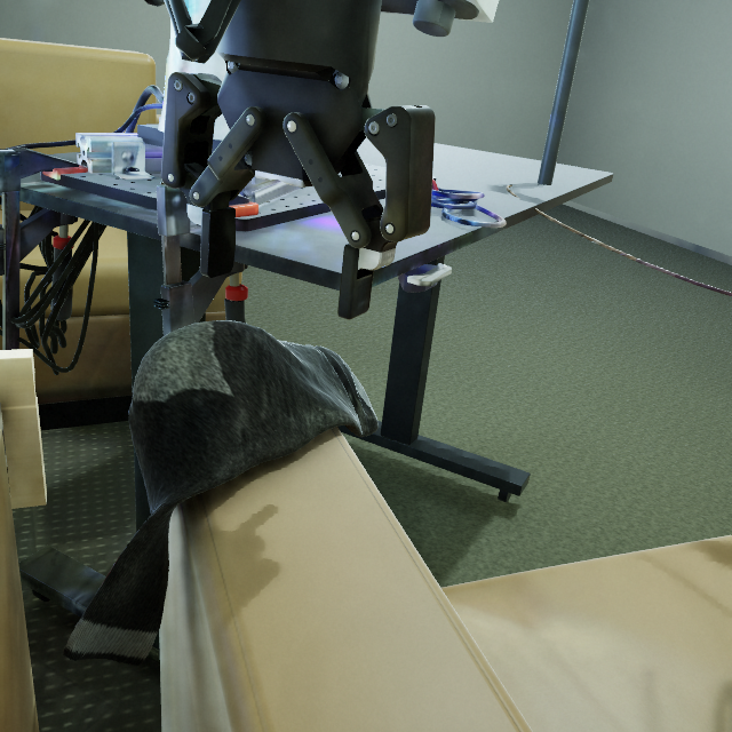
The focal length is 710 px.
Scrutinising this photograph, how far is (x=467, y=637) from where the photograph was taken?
0.955 ft

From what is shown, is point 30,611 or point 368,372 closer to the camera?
point 30,611

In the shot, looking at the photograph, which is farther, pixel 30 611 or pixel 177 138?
pixel 30 611

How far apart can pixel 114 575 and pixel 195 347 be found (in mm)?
117

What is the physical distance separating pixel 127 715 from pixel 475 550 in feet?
2.44

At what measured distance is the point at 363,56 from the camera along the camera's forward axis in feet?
1.05

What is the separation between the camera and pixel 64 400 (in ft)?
5.56

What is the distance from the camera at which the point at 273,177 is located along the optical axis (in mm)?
355

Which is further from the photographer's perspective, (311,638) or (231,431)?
(231,431)

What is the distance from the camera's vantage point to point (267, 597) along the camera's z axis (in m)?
0.30

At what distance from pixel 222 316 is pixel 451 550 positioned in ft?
2.61

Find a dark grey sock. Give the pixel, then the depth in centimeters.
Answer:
(212, 389), 36.9 centimeters

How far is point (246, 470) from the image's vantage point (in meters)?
0.38

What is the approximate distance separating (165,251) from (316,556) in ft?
1.43

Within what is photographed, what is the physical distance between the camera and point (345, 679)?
10.31 inches

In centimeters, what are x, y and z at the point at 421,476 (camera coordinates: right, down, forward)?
(13.5, 26.8, 173.4)

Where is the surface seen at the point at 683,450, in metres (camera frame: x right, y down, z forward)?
(0.891, 0.236, 2.006)

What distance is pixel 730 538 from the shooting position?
0.80 metres
